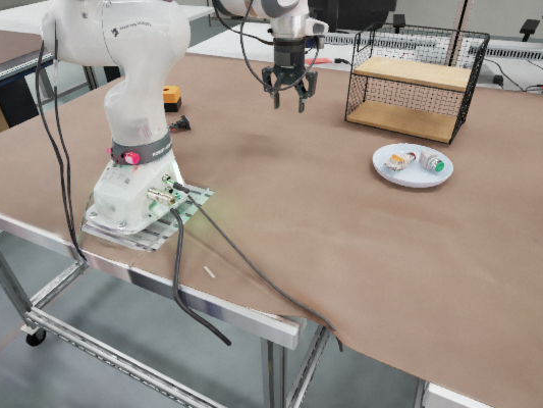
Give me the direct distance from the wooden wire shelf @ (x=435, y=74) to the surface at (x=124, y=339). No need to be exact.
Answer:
approximately 54 in
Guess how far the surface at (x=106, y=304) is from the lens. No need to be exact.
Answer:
approximately 62 in
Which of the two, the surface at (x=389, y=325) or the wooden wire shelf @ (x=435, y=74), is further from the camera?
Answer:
the wooden wire shelf @ (x=435, y=74)
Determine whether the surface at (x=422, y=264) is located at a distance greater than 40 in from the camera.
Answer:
no
